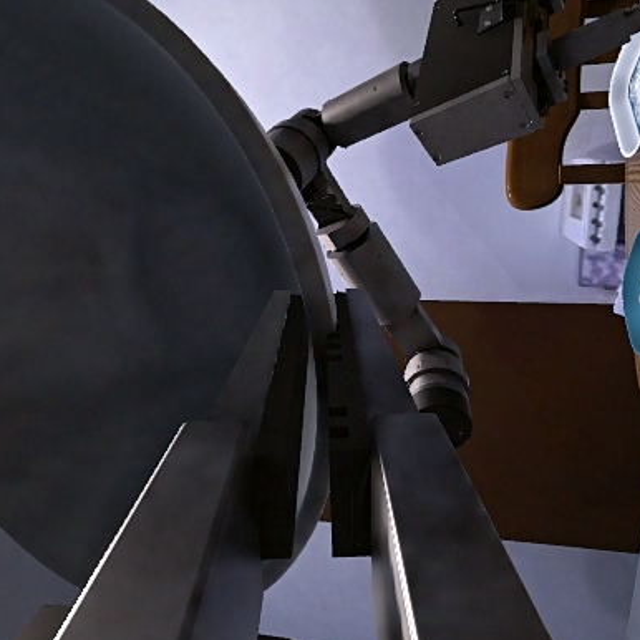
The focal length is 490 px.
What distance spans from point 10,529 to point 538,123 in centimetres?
32.7

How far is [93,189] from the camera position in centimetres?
14.8

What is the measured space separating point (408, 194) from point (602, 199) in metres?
0.709

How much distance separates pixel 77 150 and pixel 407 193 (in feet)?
6.306

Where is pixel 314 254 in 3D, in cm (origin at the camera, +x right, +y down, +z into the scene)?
(-0.1, -1.0, 7.2)

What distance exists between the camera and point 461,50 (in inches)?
12.84

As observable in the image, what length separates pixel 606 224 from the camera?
5.605 feet

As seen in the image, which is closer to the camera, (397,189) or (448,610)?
(448,610)

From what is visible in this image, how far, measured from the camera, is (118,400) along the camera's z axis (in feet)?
0.534

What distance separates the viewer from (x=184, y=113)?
111 millimetres

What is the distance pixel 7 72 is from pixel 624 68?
0.727 m

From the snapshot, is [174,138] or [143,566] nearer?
[143,566]

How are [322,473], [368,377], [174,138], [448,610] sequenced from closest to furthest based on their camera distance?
[448,610], [368,377], [322,473], [174,138]

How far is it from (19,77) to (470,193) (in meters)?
1.960

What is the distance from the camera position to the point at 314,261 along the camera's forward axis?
7.1 cm

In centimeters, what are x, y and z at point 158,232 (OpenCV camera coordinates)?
(-5.1, -2.8, 15.4)

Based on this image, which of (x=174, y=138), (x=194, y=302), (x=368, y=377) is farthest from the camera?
(x=194, y=302)

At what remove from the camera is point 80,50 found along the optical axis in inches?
4.08

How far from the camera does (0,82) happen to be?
0.117m

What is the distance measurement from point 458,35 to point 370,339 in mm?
353

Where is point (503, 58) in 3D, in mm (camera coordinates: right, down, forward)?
(115, -163, 291)

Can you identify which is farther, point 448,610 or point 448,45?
point 448,45

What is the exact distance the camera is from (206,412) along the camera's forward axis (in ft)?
0.505
